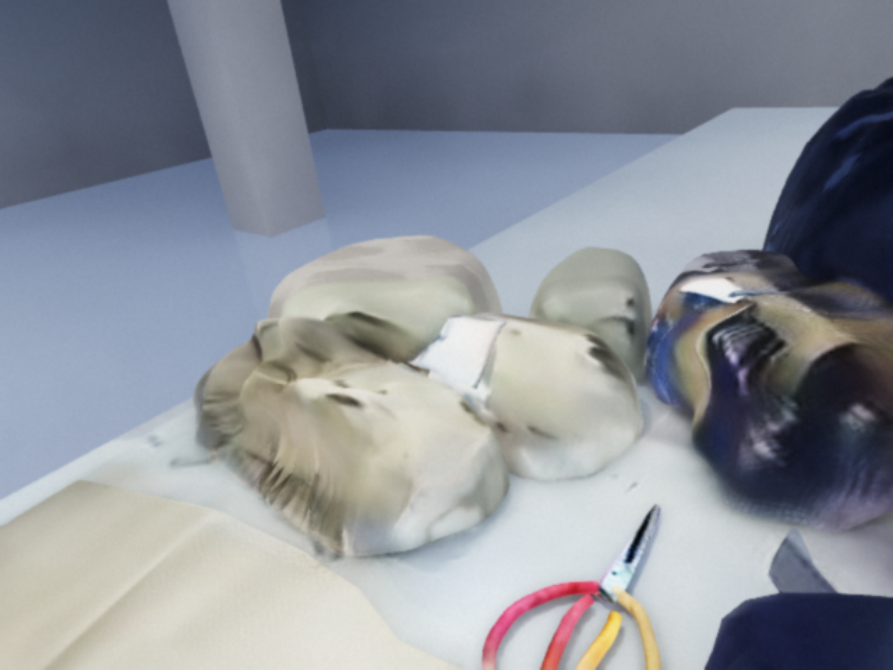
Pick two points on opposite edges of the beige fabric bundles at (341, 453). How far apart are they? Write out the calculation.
True size ≈ 18.4 cm
Edges: (295, 527), (400, 362)
Apparent size = √((400 − 295)² + (527 − 362)²) = 196 px
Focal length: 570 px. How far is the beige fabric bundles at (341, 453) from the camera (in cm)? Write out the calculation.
Depth = focal length × true size / apparent size = 570 × 18.4 / 196 = 53.5 cm
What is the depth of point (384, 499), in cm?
45.6
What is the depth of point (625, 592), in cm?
40.4
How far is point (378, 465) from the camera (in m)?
0.451
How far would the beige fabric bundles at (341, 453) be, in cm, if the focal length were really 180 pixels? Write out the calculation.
Depth = focal length × true size / apparent size = 180 × 18.4 / 196 = 16.9 cm
